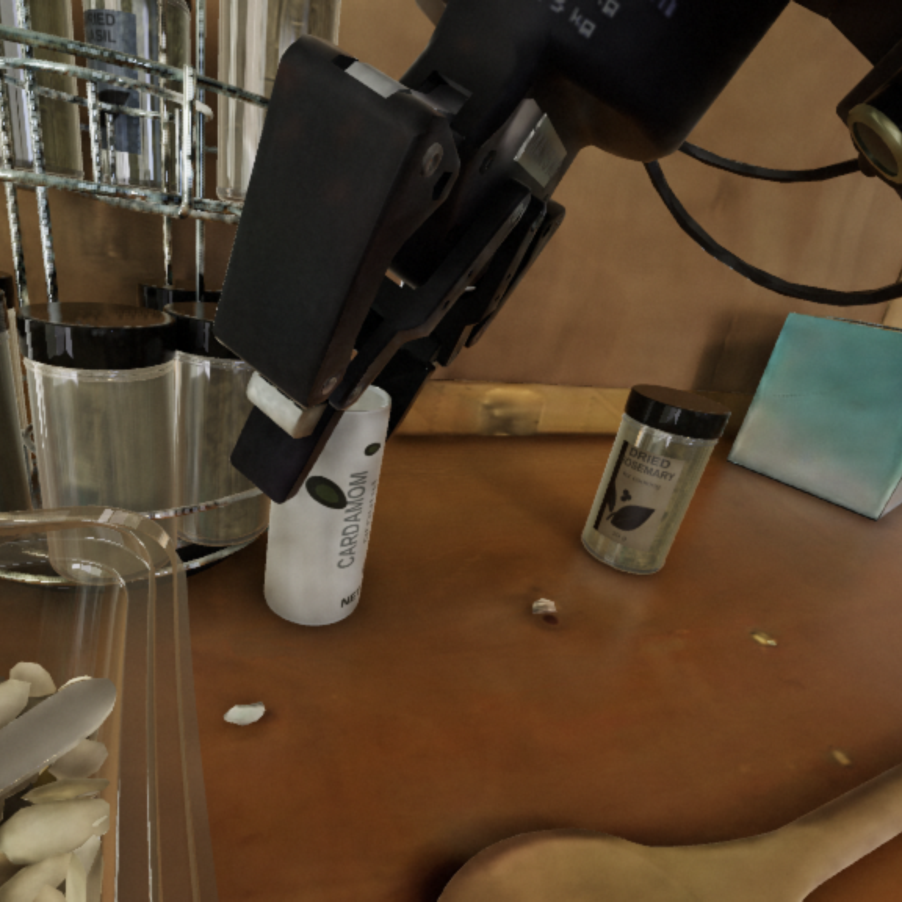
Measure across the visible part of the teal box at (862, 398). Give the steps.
Real size ≈ 13.3 cm
Endpoints: (821, 499), (892, 326)
Size in the image = √((892 - 821)² + (499 - 326)²) = 187 px
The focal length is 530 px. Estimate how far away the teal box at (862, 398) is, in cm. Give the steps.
Distance from the camera = focal length × real size / size in the image = 530 × 13.3 / 187 = 37.7 cm
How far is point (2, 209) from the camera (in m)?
0.274
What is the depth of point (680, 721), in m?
0.192
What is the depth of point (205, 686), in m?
0.175
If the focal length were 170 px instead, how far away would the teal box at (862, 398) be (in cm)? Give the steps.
Distance from the camera = focal length × real size / size in the image = 170 × 13.3 / 187 = 12.1 cm
